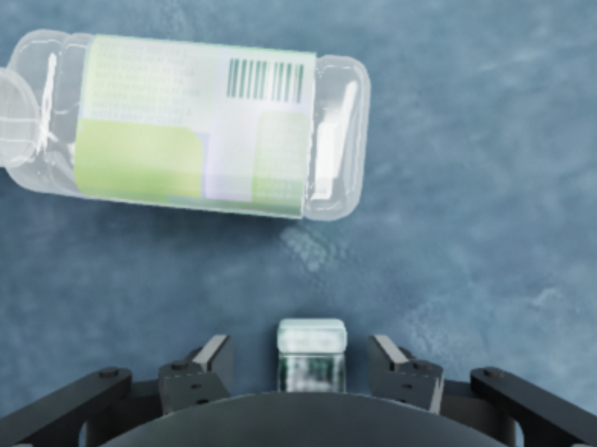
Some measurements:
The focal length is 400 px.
### Find out if the spot at pixel [108, 222] is farther than 40 cm from the camera
True or false?
false

### So how far away from us is the spot at pixel [156, 195] in this picture (centimetres)? Round it.
13 cm

### Less than 7.8 cm between the lens and the spot at pixel [570, 129]? True or false?
false

### Which is at less depth: the spot at pixel [552, 379] or the spot at pixel [220, 58]?
the spot at pixel [220, 58]

### At what distance from the camera does the spot at pixel [532, 19] appear (centimetres)? Round it.
18 cm

### What's the distance from my viewpoint to the spot at pixel [320, 268] (centimetres)? Round it.
18 cm

